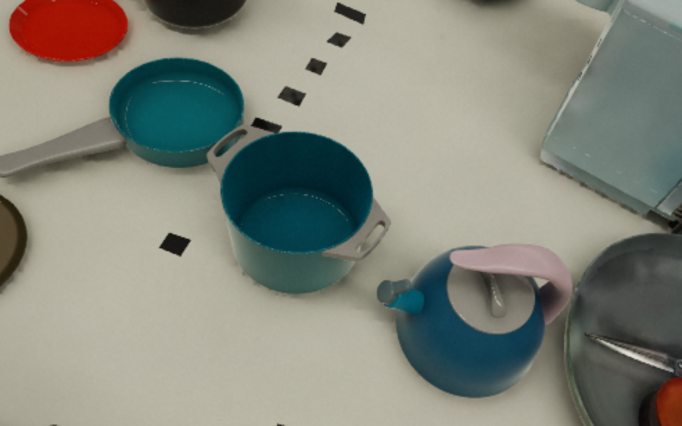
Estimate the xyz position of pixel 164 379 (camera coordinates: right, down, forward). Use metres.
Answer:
(-0.126, 0.124, 0.458)

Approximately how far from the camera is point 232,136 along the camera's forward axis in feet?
1.60

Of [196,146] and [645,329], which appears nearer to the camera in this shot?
[645,329]

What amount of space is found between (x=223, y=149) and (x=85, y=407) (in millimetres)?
238

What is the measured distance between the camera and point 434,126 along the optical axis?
61.4 cm

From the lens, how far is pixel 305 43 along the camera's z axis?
0.66m

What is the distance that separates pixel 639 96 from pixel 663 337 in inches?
8.66

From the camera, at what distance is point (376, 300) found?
1.649 ft

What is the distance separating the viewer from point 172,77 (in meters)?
0.61

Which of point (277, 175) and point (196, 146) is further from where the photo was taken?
point (196, 146)

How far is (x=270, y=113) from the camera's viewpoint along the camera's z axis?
1.984 feet

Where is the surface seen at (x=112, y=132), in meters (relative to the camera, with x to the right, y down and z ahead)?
(-0.189, -0.067, 0.548)

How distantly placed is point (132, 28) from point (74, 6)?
2.37 inches

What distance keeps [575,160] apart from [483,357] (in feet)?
0.81

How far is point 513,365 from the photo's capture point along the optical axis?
42.9 cm

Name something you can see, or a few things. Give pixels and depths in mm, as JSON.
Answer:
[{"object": "teal pot", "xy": [318, 225], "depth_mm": 536}, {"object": "blue kettle", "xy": [470, 369], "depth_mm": 428}]

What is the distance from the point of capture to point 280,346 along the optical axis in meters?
0.48
